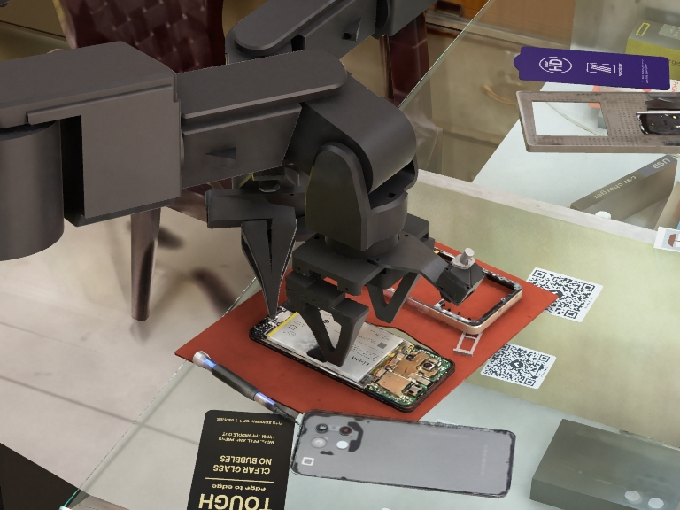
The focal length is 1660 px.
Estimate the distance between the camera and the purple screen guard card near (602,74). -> ~1.74 m
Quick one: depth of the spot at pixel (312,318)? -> ~1.30 m
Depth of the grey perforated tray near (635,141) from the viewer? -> ~1.63 m
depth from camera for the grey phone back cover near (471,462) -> ~1.25 m
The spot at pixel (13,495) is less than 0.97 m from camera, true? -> no
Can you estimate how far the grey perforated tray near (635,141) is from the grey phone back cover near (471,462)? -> ~0.50 m
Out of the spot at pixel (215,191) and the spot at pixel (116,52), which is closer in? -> the spot at pixel (116,52)
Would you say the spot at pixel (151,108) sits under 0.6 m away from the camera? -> no
